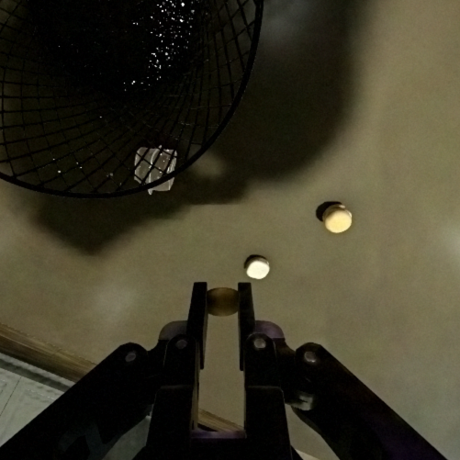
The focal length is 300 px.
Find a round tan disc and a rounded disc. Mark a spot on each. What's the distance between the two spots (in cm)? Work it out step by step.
Round tan disc: pixel (336, 219), depth ≈ 27.0 cm
Rounded disc: pixel (218, 296), depth ≈ 15.2 cm
Gap across the image ≈ 10.8 cm
Depth gap = 27.0 − 15.2 = 11.8 cm
Distance = √(gap across the image² + depth gap²) = √(10.8² + 11.8²) = 16.0 cm
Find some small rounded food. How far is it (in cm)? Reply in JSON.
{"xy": [263, 270], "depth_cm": 31.9}
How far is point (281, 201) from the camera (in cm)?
28.9
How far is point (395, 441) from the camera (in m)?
0.085
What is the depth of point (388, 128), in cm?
25.1
